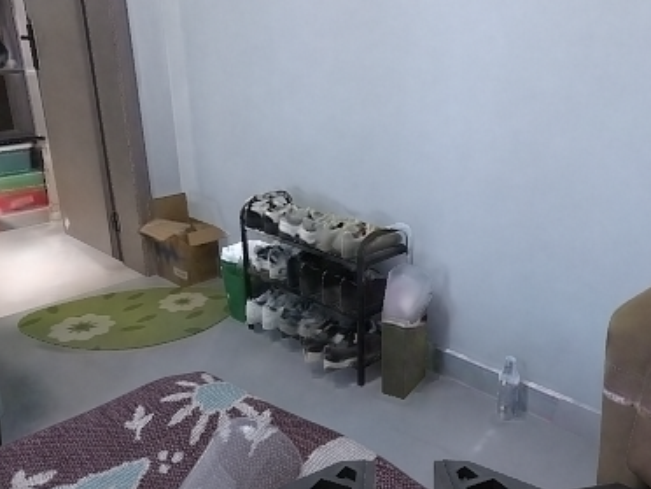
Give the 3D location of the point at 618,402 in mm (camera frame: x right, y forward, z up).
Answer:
(456, 945, -244)

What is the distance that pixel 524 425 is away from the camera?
1.862 meters

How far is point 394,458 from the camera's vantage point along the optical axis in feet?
5.719

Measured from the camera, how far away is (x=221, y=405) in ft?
2.089

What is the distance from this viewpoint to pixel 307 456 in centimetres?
56.4

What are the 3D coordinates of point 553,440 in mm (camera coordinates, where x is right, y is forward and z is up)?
(667, 1783, -570)

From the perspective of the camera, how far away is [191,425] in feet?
2.049

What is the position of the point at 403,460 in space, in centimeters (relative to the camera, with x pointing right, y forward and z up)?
(22.0, 173.4, -59.9)

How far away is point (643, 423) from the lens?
885 mm

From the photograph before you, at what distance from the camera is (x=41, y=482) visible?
1.910 ft

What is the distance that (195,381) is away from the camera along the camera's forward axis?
68.3 cm

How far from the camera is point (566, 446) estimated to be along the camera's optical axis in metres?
1.758
